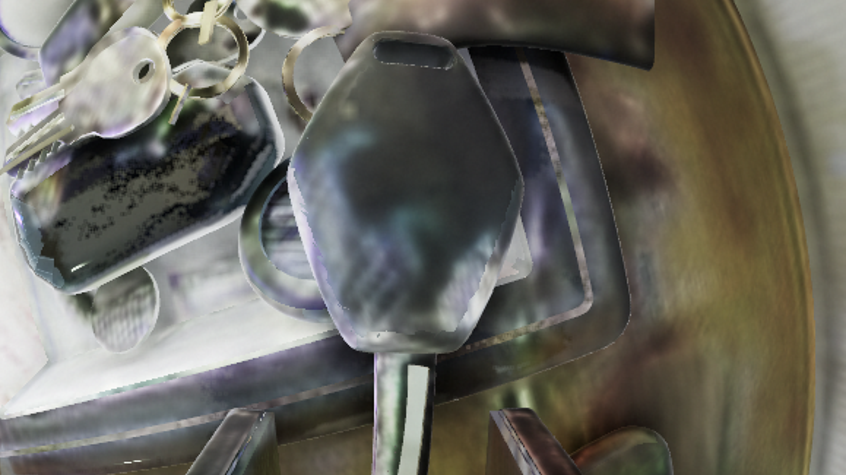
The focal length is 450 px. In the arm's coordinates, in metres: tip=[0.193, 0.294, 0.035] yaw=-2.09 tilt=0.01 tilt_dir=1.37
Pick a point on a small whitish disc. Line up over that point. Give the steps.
Small whitish disc: pixel (120, 303)
Spot straight below the gripper: (383, 396)
Gap right in the image ~ -0.060 m
Gap up in the image ~ 0.023 m
Image right, in the arm's axes = (cos(yaw), sin(yaw)) = (cos(-2.09), sin(-2.09)) = (-0.496, -0.868)
Image up, in the arm's axes = (-sin(yaw), cos(yaw)) = (0.868, -0.496)
Move = gap right * image right + gap up * image up = -0.060 * (-0.496, -0.868) + 0.023 * (0.868, -0.496) = (0.050, 0.041) m
New position = tip + move = (0.193, 0.294) + (0.050, 0.041) = (0.243, 0.335) m
Distance to move = sqrt(0.050**2 + 0.041**2) = 0.065 m
Already lined up (within 0.02 m)? 0.065 >= 0.02, so no
